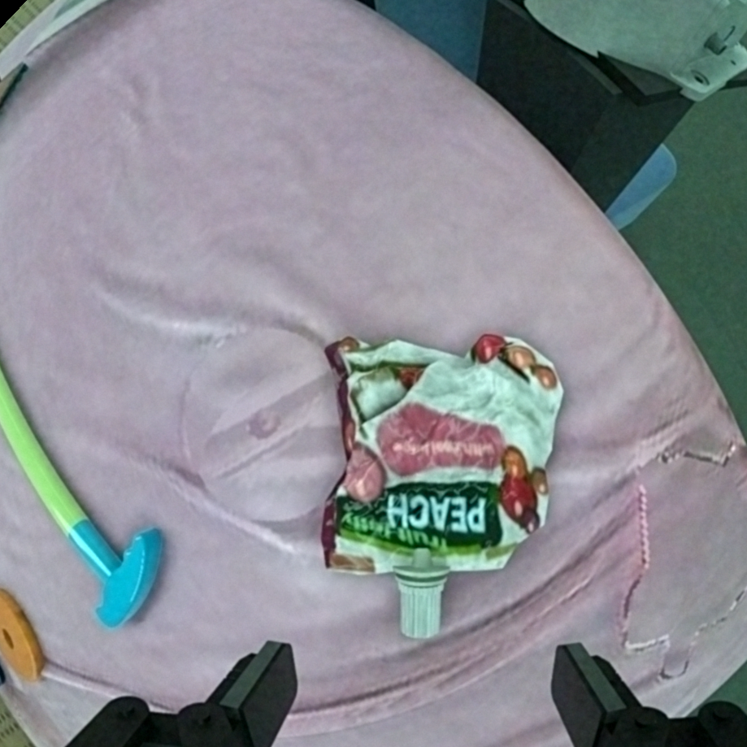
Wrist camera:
What's the camera's distance to point column 522, row 278 in inches? Answer in JSON.
Answer:
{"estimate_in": 6.8}
What distance along the pointing axis separates the jaws from point column 675, row 365 in inches? Answer in JSON.
Answer:
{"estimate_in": 2.4}
Q: lateral offset of point column 522, row 278 from the end effector's fingertips. Report lengths in inches. Answer in JSON. Use signs: + is left.
Answer:
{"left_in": -1.7}
From the gripper's perspective, how far above or below its aim is point column 522, row 278 in inches? Answer in JSON. Positive means down.
Answer:
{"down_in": -5.7}
how far should the hand go to the side and up or down to be in front of point column 615, row 84
Report lengths in inches. Answer in JSON. Count left and down as positive.
Answer:
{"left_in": -4.9, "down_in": -11.7}
What planar nudge makes the fingers point straight at point column 675, row 365 in inches? Answer in JSON. Positive means left and down.
Answer:
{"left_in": -4.9, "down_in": -4.2}
